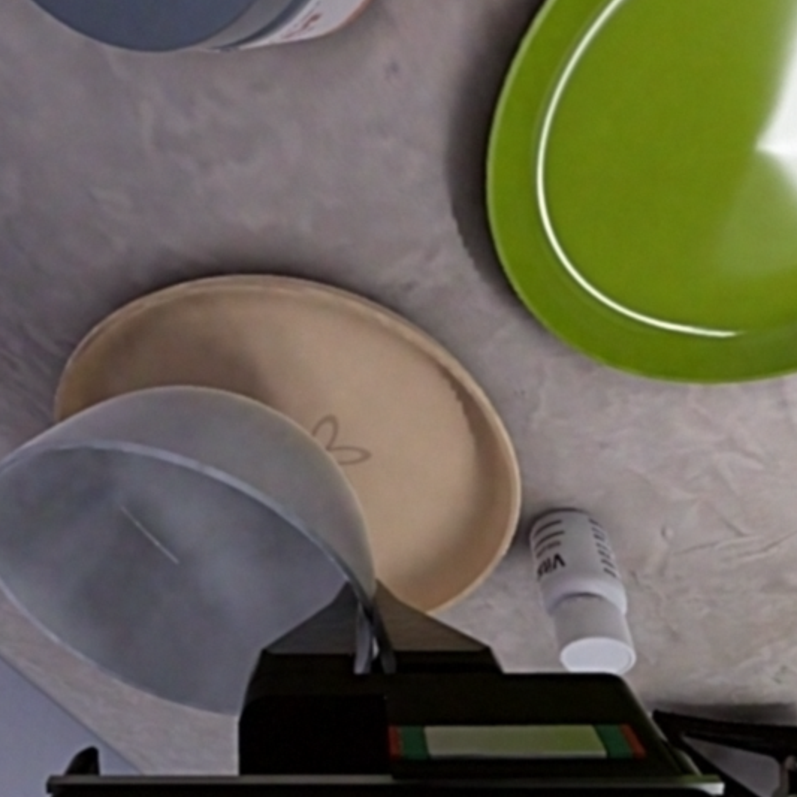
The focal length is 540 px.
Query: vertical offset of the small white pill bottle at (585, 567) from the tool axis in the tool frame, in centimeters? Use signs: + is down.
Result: 1.4
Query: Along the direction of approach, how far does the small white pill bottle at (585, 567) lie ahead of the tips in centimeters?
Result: 4.3
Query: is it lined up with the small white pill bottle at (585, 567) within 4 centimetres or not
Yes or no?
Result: no
